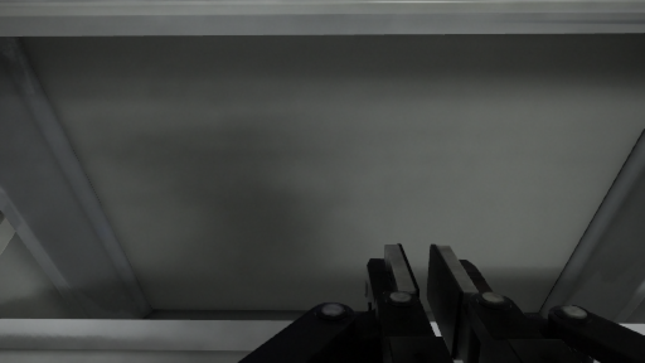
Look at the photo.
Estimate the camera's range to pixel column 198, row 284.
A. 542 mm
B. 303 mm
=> A
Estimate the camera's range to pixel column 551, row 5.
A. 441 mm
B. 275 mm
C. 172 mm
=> C
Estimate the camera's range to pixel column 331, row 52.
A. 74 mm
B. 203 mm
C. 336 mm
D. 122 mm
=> C
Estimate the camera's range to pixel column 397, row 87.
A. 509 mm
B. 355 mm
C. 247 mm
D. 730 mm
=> B
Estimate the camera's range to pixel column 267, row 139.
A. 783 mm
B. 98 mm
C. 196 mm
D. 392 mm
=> D
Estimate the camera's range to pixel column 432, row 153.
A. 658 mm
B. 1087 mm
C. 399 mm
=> C
